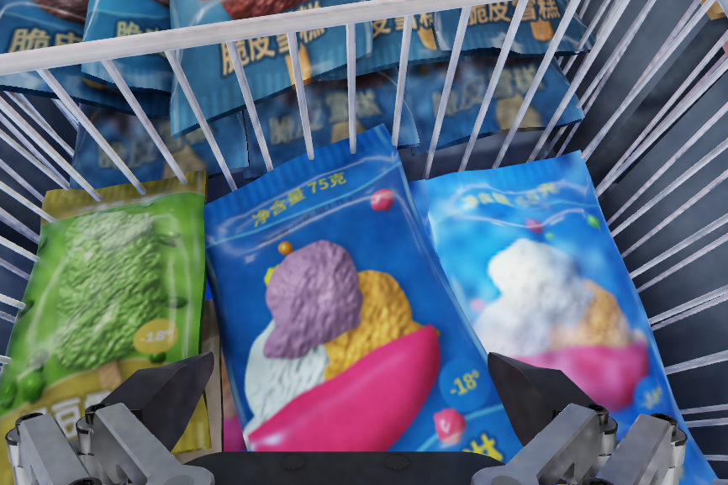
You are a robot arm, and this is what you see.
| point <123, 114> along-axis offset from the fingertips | 6.9 cm |
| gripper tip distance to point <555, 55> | 17.6 cm |
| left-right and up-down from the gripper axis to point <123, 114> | left by 11.3 cm / up by 9.4 cm |
